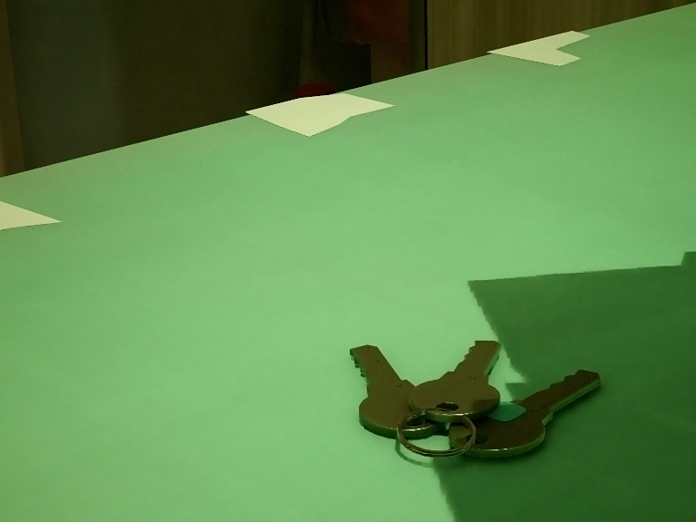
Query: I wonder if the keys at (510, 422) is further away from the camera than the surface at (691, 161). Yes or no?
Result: No
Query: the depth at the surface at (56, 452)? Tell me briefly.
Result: Close to 291 millimeters.
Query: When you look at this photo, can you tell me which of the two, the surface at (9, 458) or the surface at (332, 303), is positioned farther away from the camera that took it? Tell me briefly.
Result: It's the surface at (332, 303).
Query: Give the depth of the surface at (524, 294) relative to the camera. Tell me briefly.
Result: Roughly 360 millimeters.
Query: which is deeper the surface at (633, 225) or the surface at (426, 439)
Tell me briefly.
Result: That's the surface at (633, 225).
